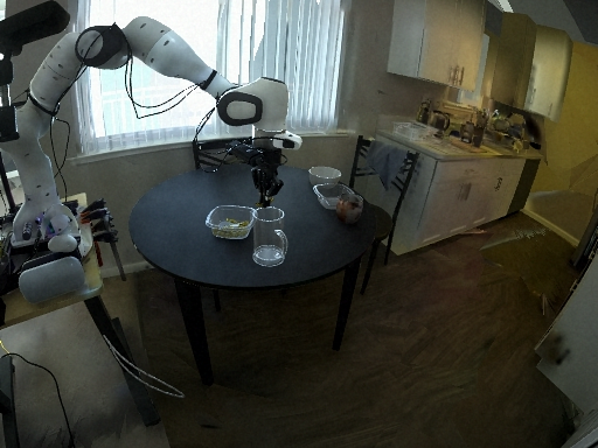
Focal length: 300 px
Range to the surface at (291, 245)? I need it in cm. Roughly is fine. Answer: I'd say 102 cm.
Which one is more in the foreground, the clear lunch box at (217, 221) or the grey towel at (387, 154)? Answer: I'd say the clear lunch box.
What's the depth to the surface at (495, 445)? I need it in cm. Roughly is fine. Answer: The surface at (495, 445) sits about 94 cm away.
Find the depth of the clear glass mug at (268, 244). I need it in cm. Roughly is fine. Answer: The camera is 87 cm from the clear glass mug at (268, 244).
